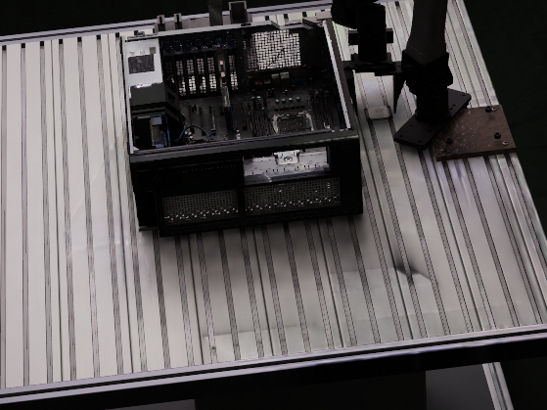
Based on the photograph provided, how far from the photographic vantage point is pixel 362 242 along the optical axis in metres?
3.837

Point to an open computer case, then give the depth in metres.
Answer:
[274, 123], 4.126 metres

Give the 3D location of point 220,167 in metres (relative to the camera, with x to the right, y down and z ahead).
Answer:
(-0.095, -0.067, 3.798)

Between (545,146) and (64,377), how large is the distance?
2235 mm

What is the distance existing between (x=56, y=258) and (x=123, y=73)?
0.412 meters

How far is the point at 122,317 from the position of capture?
12.165ft

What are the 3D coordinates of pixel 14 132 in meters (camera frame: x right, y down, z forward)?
(-0.516, -0.144, 4.211)

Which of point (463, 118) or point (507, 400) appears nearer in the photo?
point (463, 118)

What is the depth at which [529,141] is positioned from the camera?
5526mm

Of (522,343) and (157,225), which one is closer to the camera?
(522,343)

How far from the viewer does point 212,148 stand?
3.807m

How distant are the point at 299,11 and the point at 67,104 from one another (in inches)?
22.40

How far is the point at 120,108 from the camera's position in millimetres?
4257

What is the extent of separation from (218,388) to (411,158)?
2.340 feet

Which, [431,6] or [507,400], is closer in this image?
[431,6]

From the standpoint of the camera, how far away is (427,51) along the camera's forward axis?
157.40 inches

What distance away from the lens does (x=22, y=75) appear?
4.406 metres

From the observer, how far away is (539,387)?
4.738 metres
